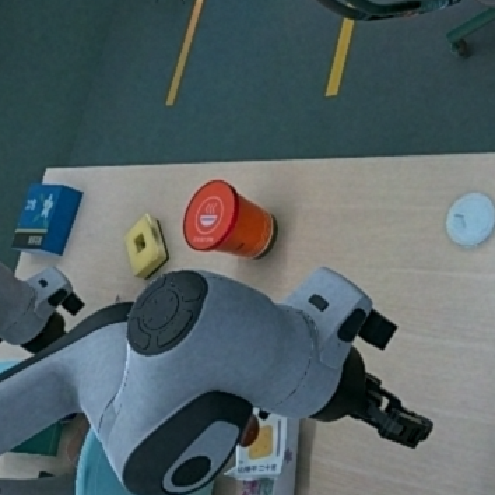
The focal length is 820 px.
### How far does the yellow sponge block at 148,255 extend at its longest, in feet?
About 0.3 feet.

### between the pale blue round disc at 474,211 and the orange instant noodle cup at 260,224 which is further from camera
The orange instant noodle cup.

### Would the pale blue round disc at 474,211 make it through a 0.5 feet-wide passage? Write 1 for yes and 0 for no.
1

